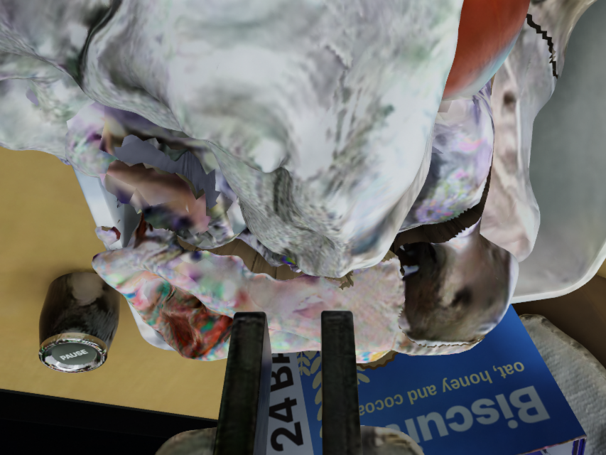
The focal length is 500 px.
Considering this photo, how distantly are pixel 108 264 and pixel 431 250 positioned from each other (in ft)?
0.504

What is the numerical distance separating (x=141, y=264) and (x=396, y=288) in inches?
4.83

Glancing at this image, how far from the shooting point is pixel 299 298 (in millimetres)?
252

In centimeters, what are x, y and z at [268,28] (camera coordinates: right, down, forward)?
(-0.9, -5.1, 12.8)

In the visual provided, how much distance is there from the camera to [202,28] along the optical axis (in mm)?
123

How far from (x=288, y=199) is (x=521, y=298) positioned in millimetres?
248

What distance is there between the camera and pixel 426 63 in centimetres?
13.1

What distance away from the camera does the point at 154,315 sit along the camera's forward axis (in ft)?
0.917

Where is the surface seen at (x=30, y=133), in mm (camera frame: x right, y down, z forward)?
(-92, -32, 172)

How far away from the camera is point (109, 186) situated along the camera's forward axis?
0.576ft

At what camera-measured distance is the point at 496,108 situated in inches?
10.77

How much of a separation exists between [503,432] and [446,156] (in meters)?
0.243

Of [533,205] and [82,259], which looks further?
[82,259]

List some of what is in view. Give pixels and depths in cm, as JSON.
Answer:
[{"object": "dark brown cylinder", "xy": [85, 336], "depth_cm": 43.6}]

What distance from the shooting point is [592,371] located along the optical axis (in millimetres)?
490

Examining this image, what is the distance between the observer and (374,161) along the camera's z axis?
0.447 feet

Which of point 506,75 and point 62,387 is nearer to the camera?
point 506,75

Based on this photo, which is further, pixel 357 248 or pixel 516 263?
pixel 516 263
